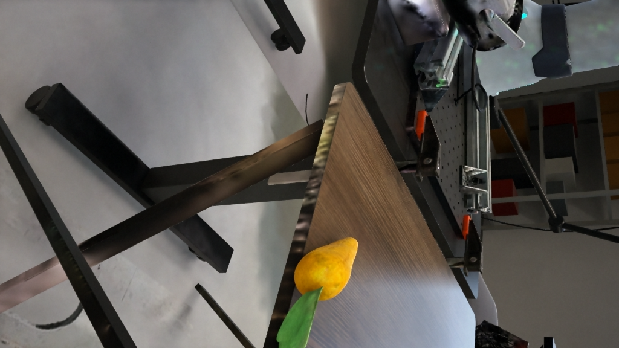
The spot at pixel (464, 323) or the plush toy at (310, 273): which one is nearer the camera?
the plush toy at (310, 273)
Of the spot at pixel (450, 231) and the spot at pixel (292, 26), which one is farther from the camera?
the spot at pixel (292, 26)
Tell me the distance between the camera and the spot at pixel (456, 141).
around 936mm
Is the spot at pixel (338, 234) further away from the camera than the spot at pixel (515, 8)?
nope
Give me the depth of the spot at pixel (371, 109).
around 657mm
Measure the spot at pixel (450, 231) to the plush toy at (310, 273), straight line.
around 519mm
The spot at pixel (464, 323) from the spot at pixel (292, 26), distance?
around 1139mm
